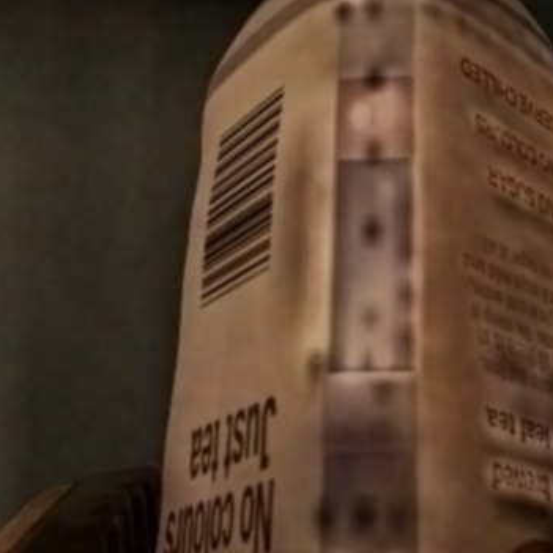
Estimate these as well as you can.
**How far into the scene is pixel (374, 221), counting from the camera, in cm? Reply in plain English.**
Somewhere near 11.9 cm.

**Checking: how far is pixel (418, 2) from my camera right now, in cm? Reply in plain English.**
It's roughly 13.5 cm from the lens.

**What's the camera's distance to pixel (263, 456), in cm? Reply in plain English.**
10.9 cm, roughly.

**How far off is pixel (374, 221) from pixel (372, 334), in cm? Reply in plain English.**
It's about 1.7 cm.

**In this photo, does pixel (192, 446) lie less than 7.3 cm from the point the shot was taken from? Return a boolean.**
false

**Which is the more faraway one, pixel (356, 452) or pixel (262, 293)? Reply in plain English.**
I think pixel (262, 293).

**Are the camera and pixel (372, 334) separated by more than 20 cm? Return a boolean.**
false

